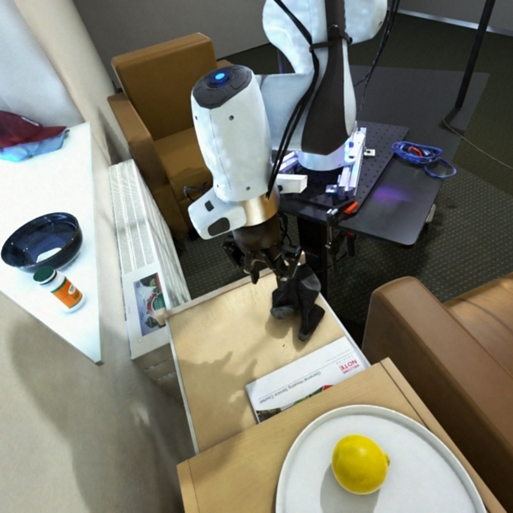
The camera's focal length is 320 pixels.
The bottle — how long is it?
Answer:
Approximately 11.1cm
